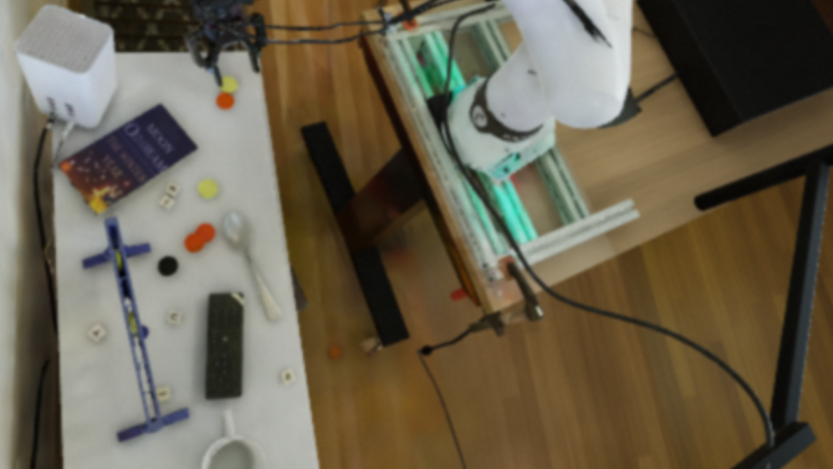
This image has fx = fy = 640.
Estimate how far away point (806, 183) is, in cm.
107.0
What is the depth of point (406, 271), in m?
1.834
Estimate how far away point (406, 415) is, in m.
1.689
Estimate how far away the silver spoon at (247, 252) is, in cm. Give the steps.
Actual size ~ 19.3 cm
Edge pixels: (228, 214), (279, 317)
Size in pixels = sqrt((279 - 228)**2 + (317 - 214)**2) = 115 px
Depth = focal length * actual size / size in pixels = 640 * 19.3 / 115 = 107.4 cm
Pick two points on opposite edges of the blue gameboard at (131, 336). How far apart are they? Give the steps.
Actual size ~ 26.3 cm
Edge pixels: (104, 218), (154, 432)
Size in pixels = sqrt((154 - 104)**2 + (432 - 218)**2) = 220 px
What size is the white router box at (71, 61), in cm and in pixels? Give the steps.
Actual size ~ 21.1 cm
Edge pixels: (50, 5), (96, 125)
Size in pixels = sqrt((96 - 50)**2 + (125 - 5)**2) = 129 px
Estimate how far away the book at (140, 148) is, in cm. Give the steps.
Actual size ~ 19.2 cm
Edge pixels: (76, 191), (178, 124)
Size in pixels = sqrt((178 - 76)**2 + (191 - 124)**2) = 122 px
Depth = focal length * actual size / size in pixels = 640 * 19.2 / 122 = 100.7 cm
